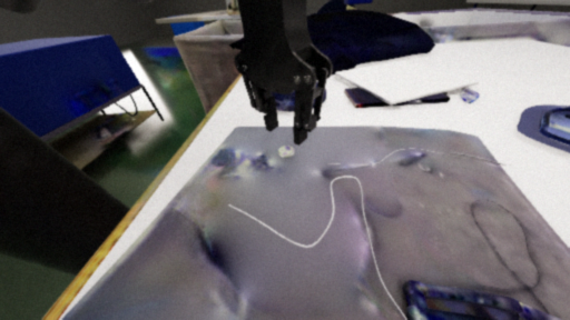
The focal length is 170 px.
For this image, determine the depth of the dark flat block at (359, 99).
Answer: 30.4 cm
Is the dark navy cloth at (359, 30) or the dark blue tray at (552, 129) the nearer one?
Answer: The dark blue tray
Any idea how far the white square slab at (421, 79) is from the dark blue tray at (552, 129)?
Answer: 18.7 cm
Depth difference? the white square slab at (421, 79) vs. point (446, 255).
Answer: 21.7 cm
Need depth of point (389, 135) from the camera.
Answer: 23.5 cm
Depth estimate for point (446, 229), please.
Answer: 13.9 cm
